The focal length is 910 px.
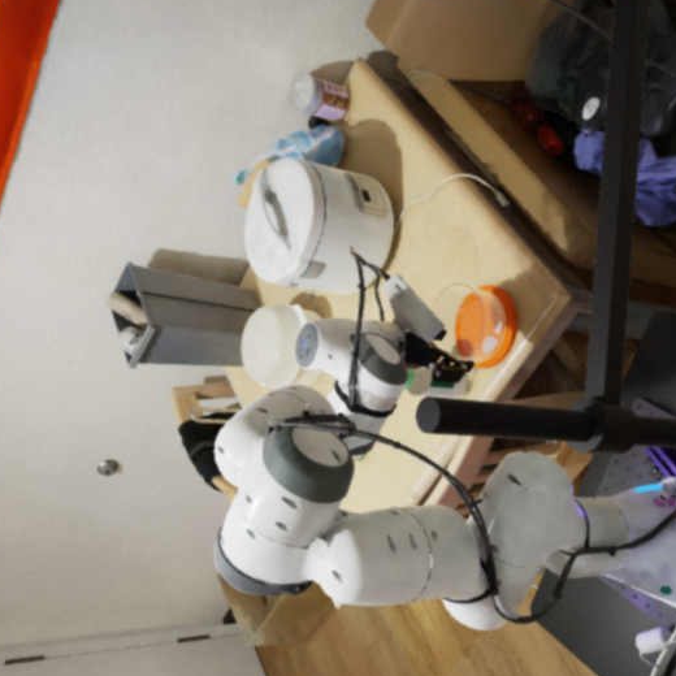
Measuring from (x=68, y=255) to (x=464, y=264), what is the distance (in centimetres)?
100.7

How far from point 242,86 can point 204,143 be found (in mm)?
164

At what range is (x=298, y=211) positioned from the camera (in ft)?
6.125

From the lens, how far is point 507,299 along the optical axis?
1684mm

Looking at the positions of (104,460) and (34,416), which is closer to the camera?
(34,416)

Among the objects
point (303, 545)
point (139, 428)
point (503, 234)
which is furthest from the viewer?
point (139, 428)

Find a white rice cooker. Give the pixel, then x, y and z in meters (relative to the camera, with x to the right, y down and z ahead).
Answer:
(286, 213), at (-0.107, -0.259, 1.913)

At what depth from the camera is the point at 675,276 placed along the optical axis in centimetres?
184.6

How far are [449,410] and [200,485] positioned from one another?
2474 mm

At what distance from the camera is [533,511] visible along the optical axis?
1.107m

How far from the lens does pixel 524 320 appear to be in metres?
1.658

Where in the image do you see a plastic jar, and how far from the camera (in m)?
(338,98), 2.135 m

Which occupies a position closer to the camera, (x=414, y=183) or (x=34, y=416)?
(x=414, y=183)

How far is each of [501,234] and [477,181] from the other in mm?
236

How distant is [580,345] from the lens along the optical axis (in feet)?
6.582

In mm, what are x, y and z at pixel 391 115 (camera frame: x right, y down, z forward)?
(120, -493, 2028)

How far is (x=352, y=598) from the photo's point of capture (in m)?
0.979

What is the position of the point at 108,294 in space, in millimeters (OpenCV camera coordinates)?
(-591, -112, 2366)

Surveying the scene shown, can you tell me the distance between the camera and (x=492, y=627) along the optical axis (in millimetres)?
1175
